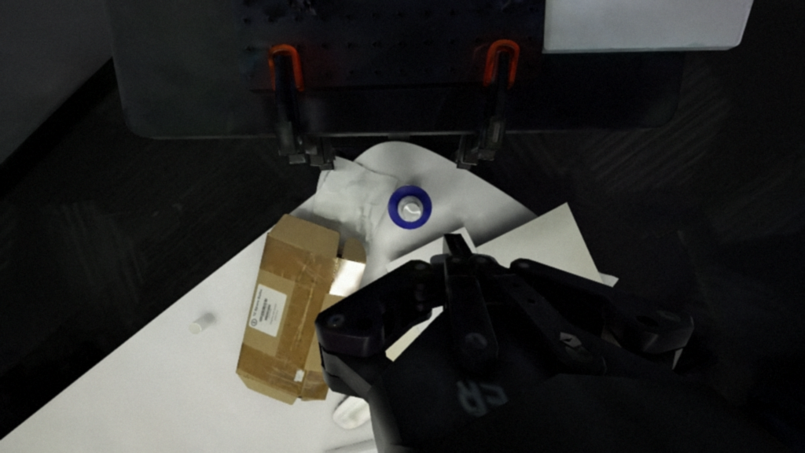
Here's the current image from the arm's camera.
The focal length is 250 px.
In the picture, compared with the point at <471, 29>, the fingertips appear lower.
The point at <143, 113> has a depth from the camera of 28 centimeters.
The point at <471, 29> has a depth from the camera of 25 centimeters.
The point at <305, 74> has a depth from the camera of 25 centimeters.
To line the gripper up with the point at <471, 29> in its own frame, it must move 17 centimeters up.
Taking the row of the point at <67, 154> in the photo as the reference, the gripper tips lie below it.
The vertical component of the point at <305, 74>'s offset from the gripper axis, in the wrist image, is 13 centimeters up.
